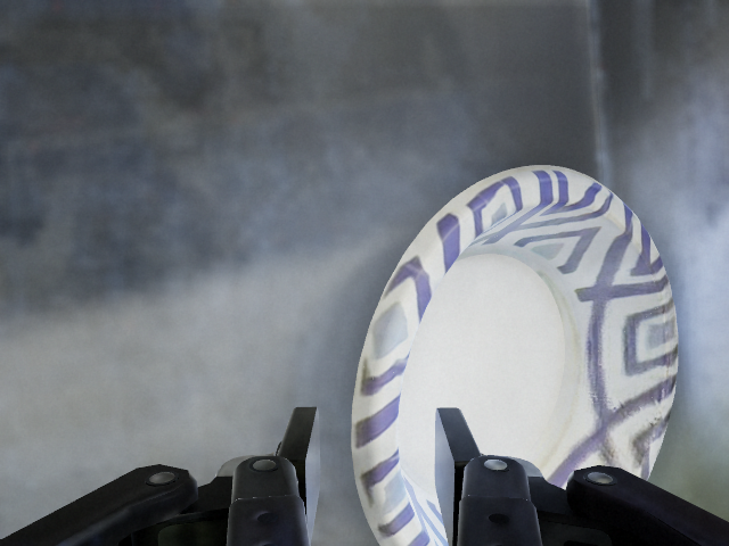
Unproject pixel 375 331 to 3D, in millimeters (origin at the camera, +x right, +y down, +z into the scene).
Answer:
(3, 17, 193)

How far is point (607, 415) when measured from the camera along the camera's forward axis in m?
0.273

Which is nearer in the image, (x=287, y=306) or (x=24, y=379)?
(x=24, y=379)

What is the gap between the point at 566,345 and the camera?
281mm

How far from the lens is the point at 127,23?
18.0 centimetres

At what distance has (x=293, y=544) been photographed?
0.300ft

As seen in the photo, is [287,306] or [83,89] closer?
[83,89]

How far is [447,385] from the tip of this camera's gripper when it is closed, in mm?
80

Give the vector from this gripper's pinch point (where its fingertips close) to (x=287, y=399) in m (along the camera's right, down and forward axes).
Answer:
(-0.028, -0.003, 0.042)

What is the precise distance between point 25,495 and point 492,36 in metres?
0.214

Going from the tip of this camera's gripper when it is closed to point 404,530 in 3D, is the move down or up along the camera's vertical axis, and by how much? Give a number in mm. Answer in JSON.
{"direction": "down", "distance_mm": 33}

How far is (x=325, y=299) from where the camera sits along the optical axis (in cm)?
22.1

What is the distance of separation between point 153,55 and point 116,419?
103 mm

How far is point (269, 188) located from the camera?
0.207 meters

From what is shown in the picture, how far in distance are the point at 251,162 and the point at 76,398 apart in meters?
0.084

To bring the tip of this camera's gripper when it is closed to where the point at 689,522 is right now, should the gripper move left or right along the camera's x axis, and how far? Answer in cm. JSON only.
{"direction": "right", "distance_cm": 4.9}

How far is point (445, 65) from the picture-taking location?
0.238m

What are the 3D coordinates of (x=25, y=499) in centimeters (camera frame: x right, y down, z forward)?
(-9.1, 6.1, 17.8)

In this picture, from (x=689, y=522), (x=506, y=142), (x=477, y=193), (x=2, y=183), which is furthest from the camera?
(x=506, y=142)

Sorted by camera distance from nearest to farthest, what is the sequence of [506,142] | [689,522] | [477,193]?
[689,522], [477,193], [506,142]

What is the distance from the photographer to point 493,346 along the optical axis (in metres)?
0.261

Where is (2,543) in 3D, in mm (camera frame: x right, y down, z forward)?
(-54, 41, 100)

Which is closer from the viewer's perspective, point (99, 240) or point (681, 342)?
point (99, 240)

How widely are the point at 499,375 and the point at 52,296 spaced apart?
0.166 meters

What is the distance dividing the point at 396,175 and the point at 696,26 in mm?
122

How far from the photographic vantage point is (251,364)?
209 mm
